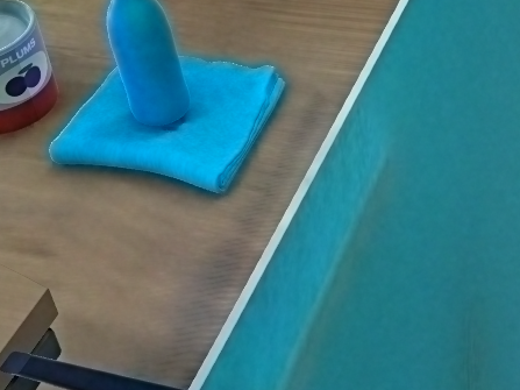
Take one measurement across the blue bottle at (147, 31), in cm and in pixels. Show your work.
Actual size ≈ 3.4 cm
Opposite edges: (110, 44), (169, 25)
Apparent size = √((169 - 110)² + (44 - 25)²) = 62 px
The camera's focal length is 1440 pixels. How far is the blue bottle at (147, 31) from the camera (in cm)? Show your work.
Depth = focal length × actual size / apparent size = 1440 × 3.4 / 62 = 79.0 cm
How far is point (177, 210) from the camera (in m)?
0.80
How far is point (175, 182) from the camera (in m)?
0.82
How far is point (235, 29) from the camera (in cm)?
92.7
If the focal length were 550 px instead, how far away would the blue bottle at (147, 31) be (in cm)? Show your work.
Depth = focal length × actual size / apparent size = 550 × 3.4 / 62 = 30.2 cm
